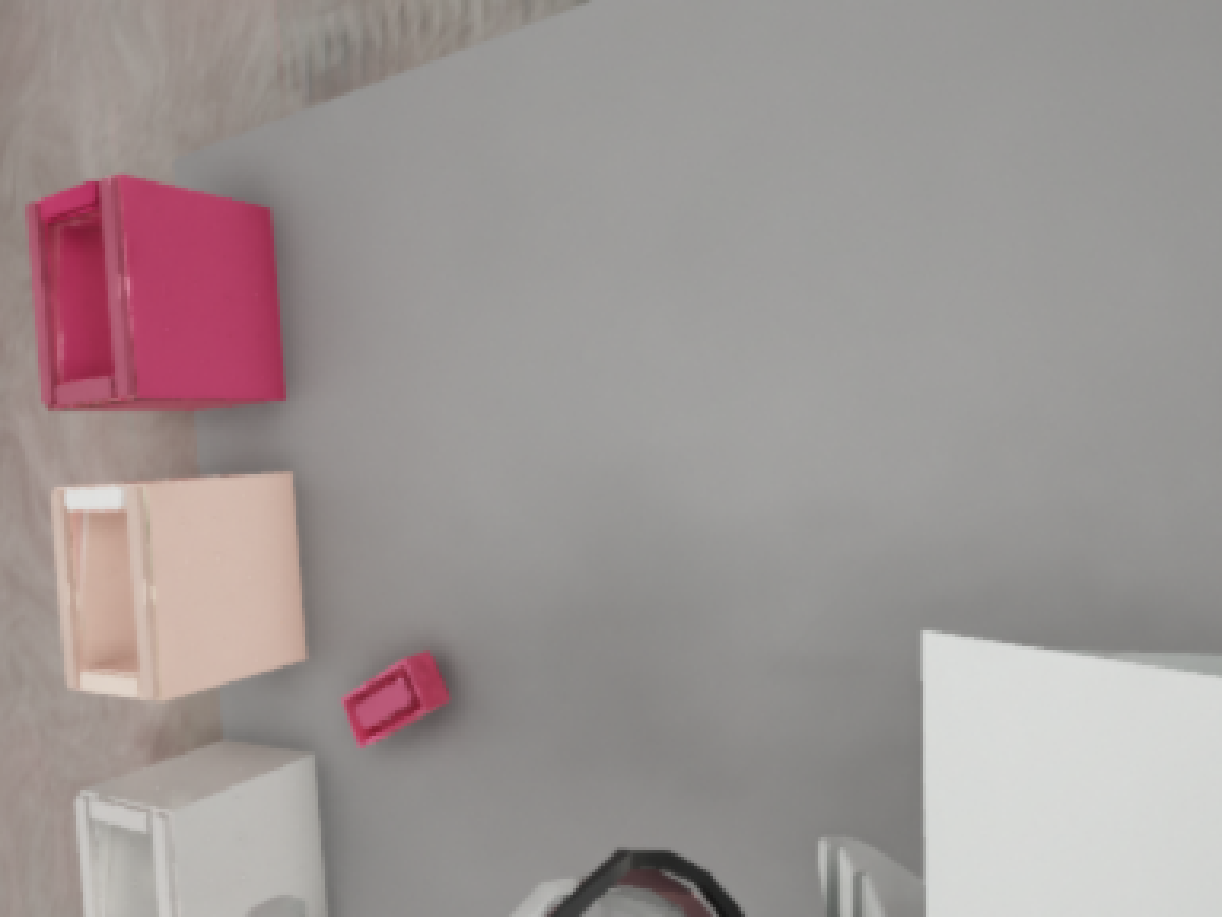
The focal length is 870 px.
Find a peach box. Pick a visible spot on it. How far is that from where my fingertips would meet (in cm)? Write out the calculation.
Where the fingertips would meet: pixel (721, 849), depth ≈ 14.6 cm
Peach box: pixel (160, 609), depth ≈ 24.6 cm
Forward = object depth - fingertip depth = 24.6 - 14.6 = 10.0 cm
Right of the fingertips ≈ -15.3 cm
Down from the fingertips ≈ -2.3 cm
Distance = √(forward² + right² + down²) = √(10.0² + (-15.3)² + (-2.3)²) = 18.4 cm
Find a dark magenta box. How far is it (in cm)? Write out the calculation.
Location: (132, 256)
Opposite edges: (146, 178), (164, 410)
Size in pixels = √((164 - 146)² + (410 - 178)²) = 233 px
Physical size ≈ 6.7 cm
Depth = focal length · physical size / size in pixels = 870 · 6.7 / 233 = 25.0 cm
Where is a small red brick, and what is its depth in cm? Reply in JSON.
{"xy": [412, 676], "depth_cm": 24.7}
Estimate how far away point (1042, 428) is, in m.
0.174
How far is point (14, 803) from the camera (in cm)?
39.6
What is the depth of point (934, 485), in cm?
18.5
